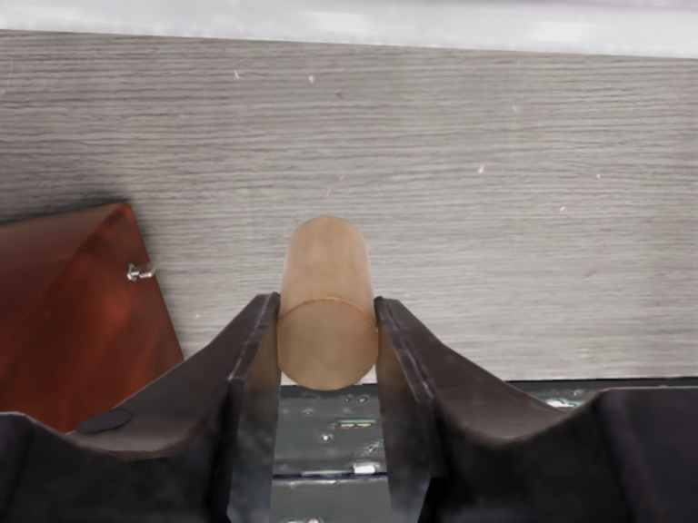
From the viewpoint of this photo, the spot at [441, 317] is three hundred forty millimetres away.
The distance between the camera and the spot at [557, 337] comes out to three hundred forty-nine millimetres.
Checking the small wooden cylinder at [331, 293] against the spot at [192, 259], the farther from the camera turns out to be the spot at [192, 259].
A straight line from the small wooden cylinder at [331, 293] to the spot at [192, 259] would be two hundred five millimetres long.
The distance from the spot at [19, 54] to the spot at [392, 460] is two hundred fifty-eight millimetres.
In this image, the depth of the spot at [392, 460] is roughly one hundred nineteen millimetres.
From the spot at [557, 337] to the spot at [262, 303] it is two hundred fifty-eight millimetres.
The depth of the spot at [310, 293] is one hundred thirty-one millimetres.
